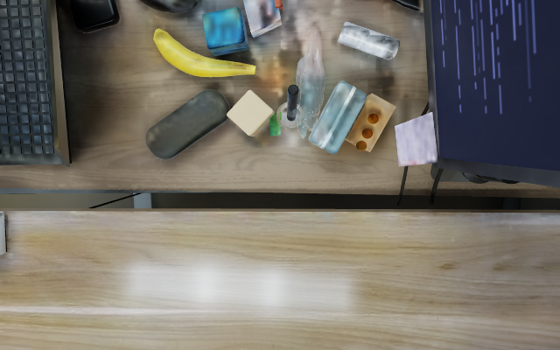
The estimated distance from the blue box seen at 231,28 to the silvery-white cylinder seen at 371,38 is 8.7 inches.
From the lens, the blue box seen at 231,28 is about 22.8 inches away.
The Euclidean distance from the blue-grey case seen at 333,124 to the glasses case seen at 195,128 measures 9.0 inches.
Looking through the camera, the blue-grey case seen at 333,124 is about 22.1 inches away.
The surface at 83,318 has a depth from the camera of 24.7 inches.
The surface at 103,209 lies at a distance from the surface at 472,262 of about 24.0 inches.
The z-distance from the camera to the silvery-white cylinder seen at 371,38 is 23.0 inches.
